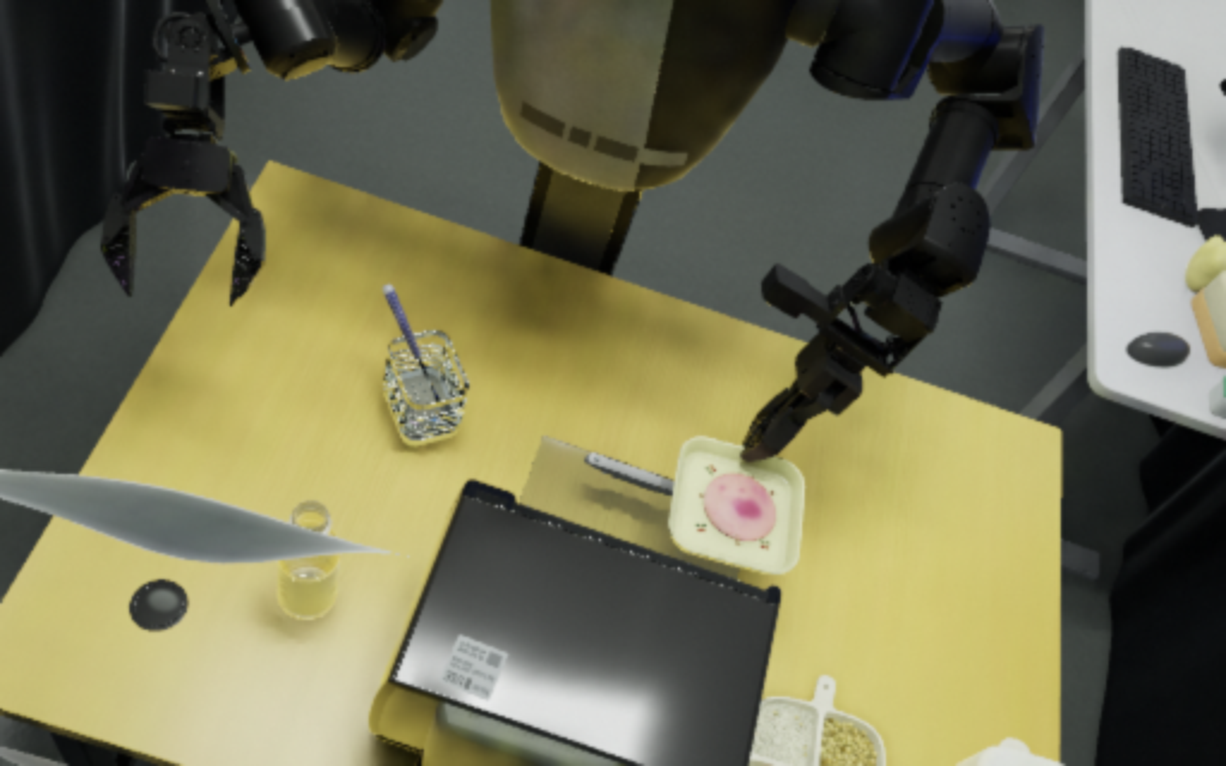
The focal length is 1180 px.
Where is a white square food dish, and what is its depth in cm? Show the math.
Pixel: (705, 544)
Edge pixels: (672, 488), (801, 523)
Size in the image = sqrt((801 - 672)^2 + (523 - 488)^2) = 134 px
True size ≈ 15.6 cm
Depth = focal length * true size / size in the image = 1180 * 15.6 / 134 = 137.4 cm
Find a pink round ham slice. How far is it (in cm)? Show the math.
Pixel: (738, 496)
Edge pixels: (703, 507), (775, 507)
Size in the image = 775 - 703 = 72 px
True size ≈ 8.6 cm
Depth = focal length * true size / size in the image = 1180 * 8.6 / 72 = 140.9 cm
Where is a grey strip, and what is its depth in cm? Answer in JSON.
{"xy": [190, 537], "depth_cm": 39.3}
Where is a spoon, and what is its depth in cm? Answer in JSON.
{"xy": [398, 317], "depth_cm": 139.4}
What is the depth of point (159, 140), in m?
1.135
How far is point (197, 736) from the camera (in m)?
1.213
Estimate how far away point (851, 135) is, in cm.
305.7
